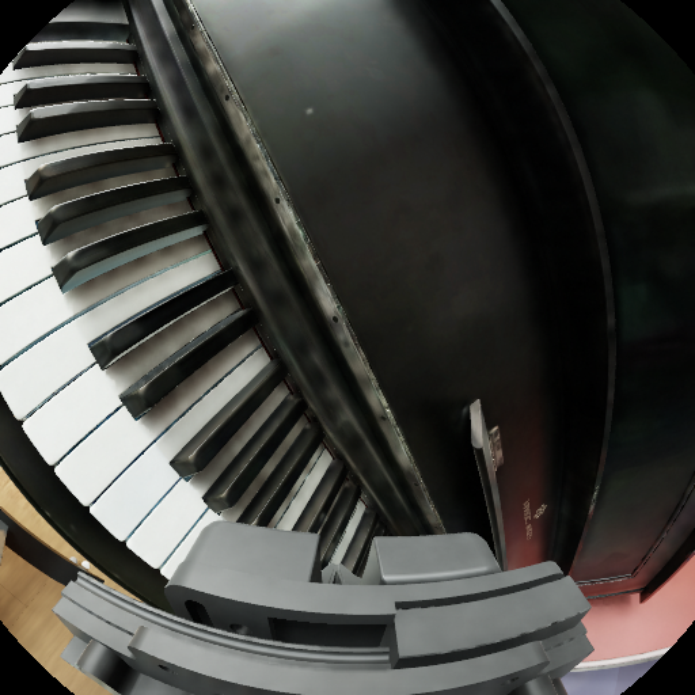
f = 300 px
The point at (292, 124) nearer to the lens than the point at (277, 367)? (yes/no) Yes
Less than 100 millimeters from the camera: is that where the point at (638, 327) is? (yes/no) No
Is it the case that the point at (12, 265) lies farther from the camera than the point at (392, 183)? (yes/no) No
delta depth the point at (633, 373) vs the point at (568, 155)? Use a full sentence. The point at (633, 373) is more remote from the camera than the point at (568, 155) by 106 millimeters.
The point at (568, 155) and the point at (638, 327): distance? Use a full sentence. The point at (568, 155) and the point at (638, 327) sit about 209 millimeters from each other.
